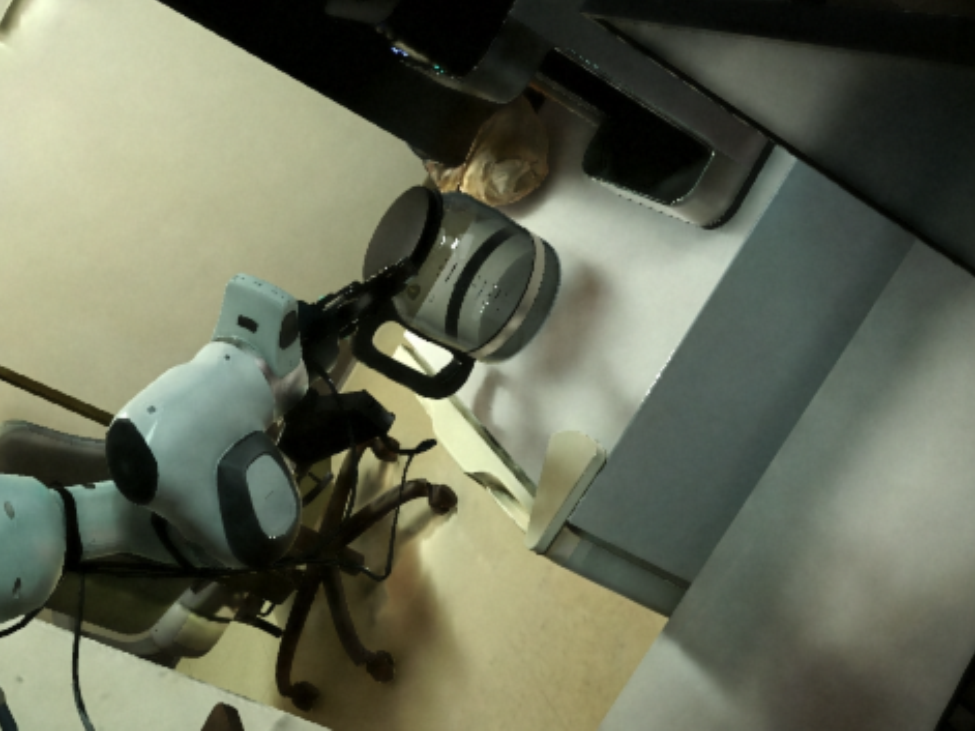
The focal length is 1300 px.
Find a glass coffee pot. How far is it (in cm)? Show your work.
Position in the image: (481, 272)
Endpoints: (402, 384), (496, 209)
Size in the image = √((496 - 402)² + (384 - 209)²) = 199 px
Physical size ≈ 19.9 cm
Distance = focal length × physical size / size in the image = 1300 × 19.9 / 199 = 130.0 cm
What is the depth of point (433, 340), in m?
1.312
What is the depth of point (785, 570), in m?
1.055
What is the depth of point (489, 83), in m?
1.031
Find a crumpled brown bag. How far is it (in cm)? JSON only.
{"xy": [522, 150], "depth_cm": 142.6}
